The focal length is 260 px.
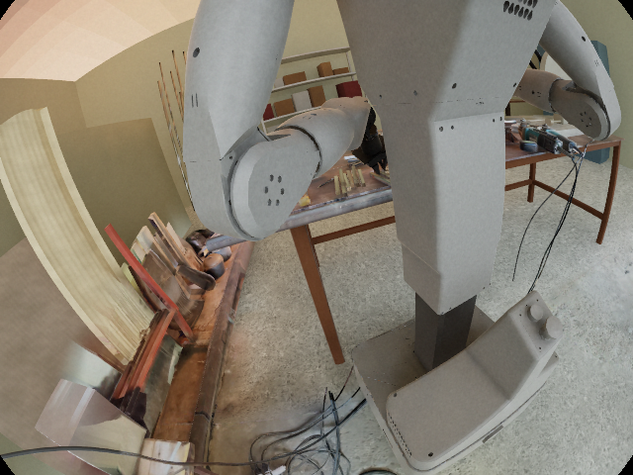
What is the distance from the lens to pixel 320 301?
0.876m

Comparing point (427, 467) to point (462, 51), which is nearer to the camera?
point (462, 51)

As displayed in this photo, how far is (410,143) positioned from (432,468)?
0.727 meters

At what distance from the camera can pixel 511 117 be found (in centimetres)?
117.6

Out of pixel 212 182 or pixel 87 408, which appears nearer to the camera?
pixel 212 182

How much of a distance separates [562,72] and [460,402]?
152.5 cm

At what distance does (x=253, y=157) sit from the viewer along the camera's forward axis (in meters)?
0.249

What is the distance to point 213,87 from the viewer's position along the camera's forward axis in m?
0.202

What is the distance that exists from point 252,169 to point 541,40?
58.7 cm

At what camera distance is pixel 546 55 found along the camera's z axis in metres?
0.689

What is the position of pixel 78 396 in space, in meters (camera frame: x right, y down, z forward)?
(-0.572, 0.382, 0.368)

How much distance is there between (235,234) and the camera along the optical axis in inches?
10.66

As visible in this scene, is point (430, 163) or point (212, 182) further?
point (430, 163)

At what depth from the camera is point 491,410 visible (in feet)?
1.189

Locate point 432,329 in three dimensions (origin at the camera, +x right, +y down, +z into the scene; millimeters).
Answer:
(290, 228, 590)

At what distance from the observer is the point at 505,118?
3.740ft

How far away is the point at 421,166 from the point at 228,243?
50.5cm
